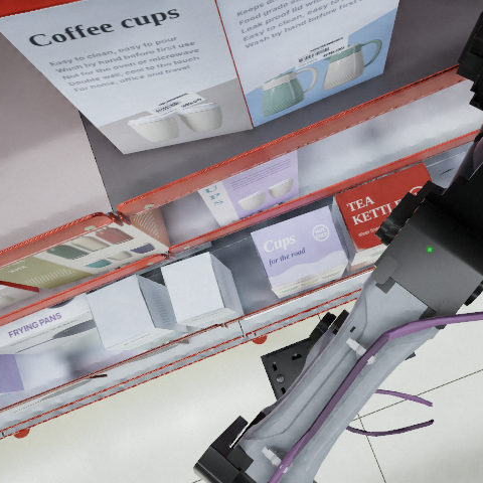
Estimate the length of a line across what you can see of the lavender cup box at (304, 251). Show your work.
Physical span ≈ 13.6 cm
Opposite edges: (262, 266), (340, 239)
Span in the image = sqrt((340 - 262)^2 + (266 - 239)^2) = 83 px
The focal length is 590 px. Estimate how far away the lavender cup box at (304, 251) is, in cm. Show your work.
Distance from the camera = focal length * physical span / span in the image = 590 * 13.6 / 83 = 96.7 cm
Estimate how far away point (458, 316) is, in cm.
41.0
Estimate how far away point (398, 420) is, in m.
1.887
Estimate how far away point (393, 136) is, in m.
0.925
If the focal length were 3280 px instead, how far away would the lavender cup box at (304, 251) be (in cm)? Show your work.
Distance from the camera = focal length * physical span / span in the image = 3280 * 13.6 / 83 = 537.4 cm
